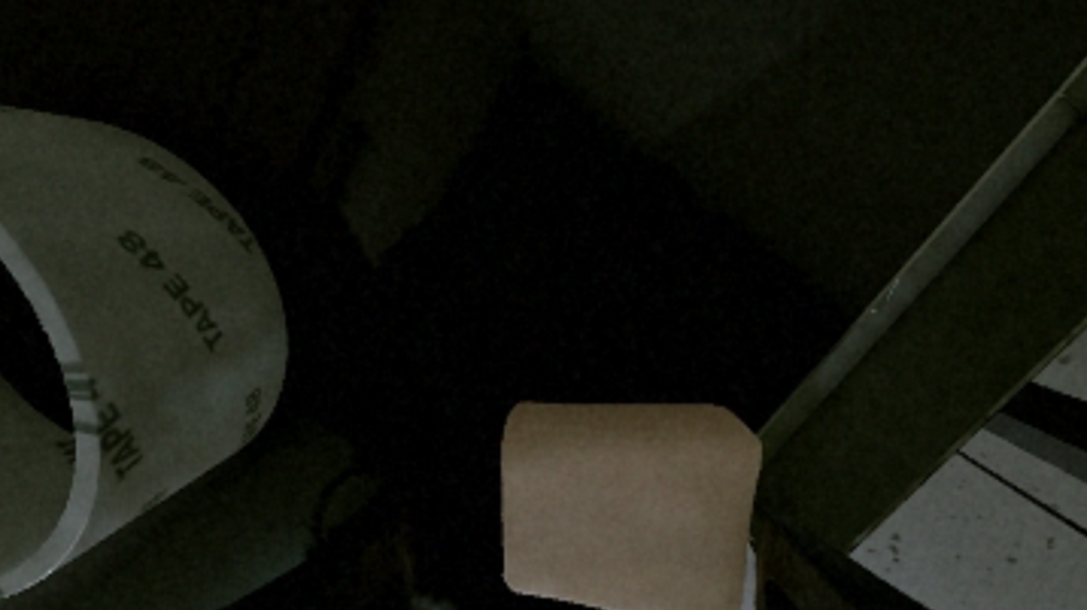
The small beige block at 690,474: how wide, in millimetres?
Answer:
49
What's the depth of the small beige block at 690,474 in this frame, in millimetres?
Answer:
95
